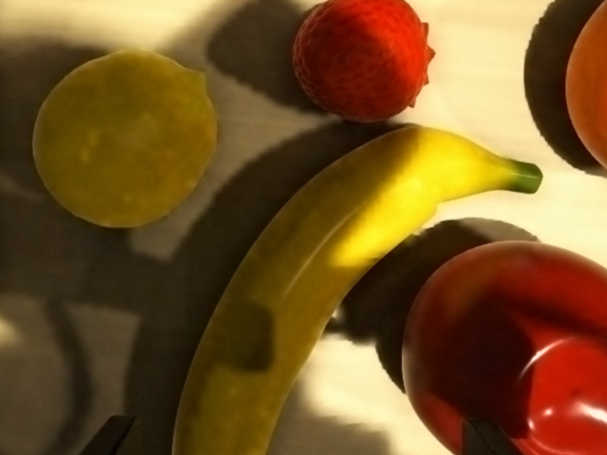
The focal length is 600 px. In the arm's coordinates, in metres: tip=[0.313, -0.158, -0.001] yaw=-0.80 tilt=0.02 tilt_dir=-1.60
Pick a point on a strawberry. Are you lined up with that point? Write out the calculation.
Strawberry: at (340, 53)
Going straight down, the gripper lands at: (295, 374)
Error right in the image ≈ 0.013 m
Error up in the image ≈ 0.101 m
Image right, in the arm's axes = (cos(yaw), sin(yaw)) = (cos(-0.80), sin(-0.80)) = (0.697, -0.717)
Image up, in the arm's axes = (-sin(yaw), cos(yaw)) = (0.717, 0.697)
Move = error right × image right + error up × image up = 0.013 × (0.697, -0.717) + 0.101 × (0.717, 0.697) = (0.081, 0.061) m
Target = tip + move = (0.313, -0.158) + (0.081, 0.061) = (0.394, -0.097) m
Distance to move = √(0.081² + 0.061²) = 0.101 m
Lined up (within 0.02 m)? 0.101 ≥ 0.02, so no
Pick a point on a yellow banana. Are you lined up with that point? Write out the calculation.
Yellow banana: at (372, 217)
Going straight down, the gripper lands at: (295, 374)
Error right in the image ≈ 0.024 m
Error up in the image ≈ 0.052 m
Image right, in the arm's axes = (cos(yaw), sin(yaw)) = (cos(-0.80), sin(-0.80)) = (0.697, -0.717)
Image up, in the arm's axes = (-sin(yaw), cos(yaw)) = (0.717, 0.697)
Move = error right × image right + error up × image up = 0.024 × (0.697, -0.717) + 0.052 × (0.717, 0.697) = (0.054, 0.019) m
Target = tip + move = (0.313, -0.158) + (0.054, 0.019) = (0.367, -0.139) m
Distance to move = √(0.054² + 0.019²) = 0.057 m
Lined up (within 0.02 m)? 0.057 ≥ 0.02, so no
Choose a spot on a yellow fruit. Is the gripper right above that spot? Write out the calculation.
Yellow fruit: at (102, 167)
Going straight down, the gripper lands at: (295, 374)
Error right in the image ≈ -0.055 m
Error up in the image ≈ 0.068 m
Image right, in the arm's axes = (cos(yaw), sin(yaw)) = (cos(-0.80), sin(-0.80)) = (0.697, -0.717)
Image up, in the arm's axes = (-sin(yaw), cos(yaw)) = (0.717, 0.697)
Move = error right × image right + error up × image up = -0.055 × (0.697, -0.717) + 0.068 × (0.717, 0.697) = (0.010, 0.087) m
Target = tip + move = (0.313, -0.158) + (0.010, 0.087) = (0.323, -0.071) m
Distance to move = √(0.010² + 0.087²) = 0.088 m
Lined up (within 0.02 m)? 0.088 ≥ 0.02, so no
